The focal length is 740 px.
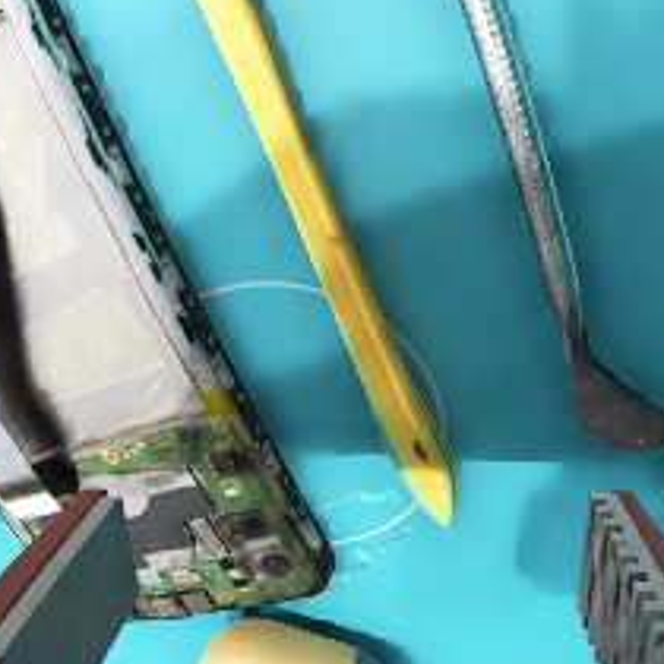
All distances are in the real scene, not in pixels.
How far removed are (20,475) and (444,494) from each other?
8.4 centimetres

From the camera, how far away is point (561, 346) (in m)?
0.12

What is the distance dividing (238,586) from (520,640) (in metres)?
0.07

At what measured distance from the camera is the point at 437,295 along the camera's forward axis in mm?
120

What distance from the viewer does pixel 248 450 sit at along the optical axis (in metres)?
0.14

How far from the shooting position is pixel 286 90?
106mm

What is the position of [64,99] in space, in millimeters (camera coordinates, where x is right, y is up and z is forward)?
(-43, 38, 109)

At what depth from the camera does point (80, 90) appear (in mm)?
109

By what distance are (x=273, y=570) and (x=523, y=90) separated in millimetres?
108

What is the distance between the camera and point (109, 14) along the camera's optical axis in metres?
0.11

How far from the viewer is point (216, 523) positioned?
0.15m

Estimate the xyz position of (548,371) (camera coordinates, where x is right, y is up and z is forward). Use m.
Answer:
(0.037, -0.006, 0.123)

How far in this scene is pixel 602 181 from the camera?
0.11 metres

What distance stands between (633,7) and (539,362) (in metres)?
0.06
